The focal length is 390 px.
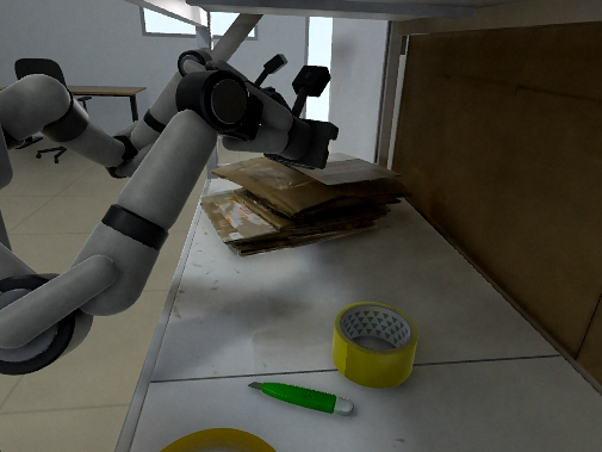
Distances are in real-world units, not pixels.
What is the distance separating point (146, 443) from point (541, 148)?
58.5 cm

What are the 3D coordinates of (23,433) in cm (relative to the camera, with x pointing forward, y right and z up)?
(145.2, -100.4, -75.0)

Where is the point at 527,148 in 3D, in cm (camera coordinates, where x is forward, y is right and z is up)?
(56.4, 32.7, 11.2)

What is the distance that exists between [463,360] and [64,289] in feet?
1.42

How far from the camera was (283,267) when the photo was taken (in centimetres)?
65.7

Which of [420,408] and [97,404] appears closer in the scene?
[420,408]

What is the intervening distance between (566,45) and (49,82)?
77.1 cm

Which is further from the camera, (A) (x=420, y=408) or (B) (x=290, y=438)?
(A) (x=420, y=408)

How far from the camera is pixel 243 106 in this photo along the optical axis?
43.2 cm

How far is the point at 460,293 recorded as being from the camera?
0.60 m

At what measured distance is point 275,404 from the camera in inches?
16.06

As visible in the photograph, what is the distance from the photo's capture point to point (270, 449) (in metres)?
0.31

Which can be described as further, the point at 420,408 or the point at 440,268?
the point at 440,268

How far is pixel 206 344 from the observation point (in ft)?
1.59

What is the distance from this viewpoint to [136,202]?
0.39 meters

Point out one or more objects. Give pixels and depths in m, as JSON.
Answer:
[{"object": "green utility knife", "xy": [328, 400], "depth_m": 0.405}, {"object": "flat carton", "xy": [233, 217], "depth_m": 0.748}]

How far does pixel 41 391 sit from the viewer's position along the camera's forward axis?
5.319 ft

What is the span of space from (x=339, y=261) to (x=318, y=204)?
10.6cm
